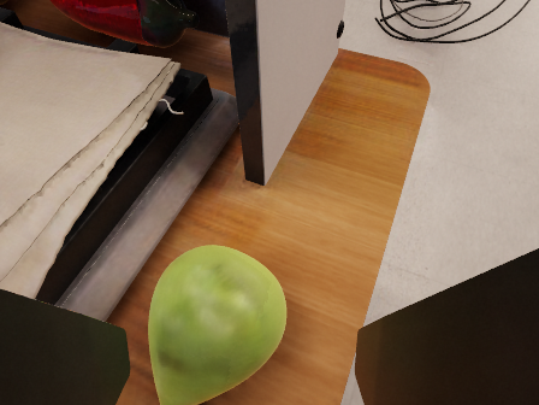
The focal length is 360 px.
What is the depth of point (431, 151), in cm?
84.9
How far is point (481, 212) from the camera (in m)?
0.75
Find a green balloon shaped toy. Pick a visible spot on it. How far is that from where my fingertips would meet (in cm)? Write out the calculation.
Where the fingertips would meet: at (242, 349), depth: about 8.0 cm
Green balloon shaped toy: at (207, 321), depth: about 8.0 cm
Ahead = object depth - fingertip depth = 8.0 - 8.0 = 0.0 cm
Right of the fingertips: about -0.8 cm
Down from the fingertips: about -0.6 cm
Straight-line distance = sqrt(ahead^2 + right^2 + down^2) = sqrt(0.0^2 + (-0.8)^2 + (-0.6)^2) = 1.0 cm
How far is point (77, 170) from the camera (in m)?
0.10
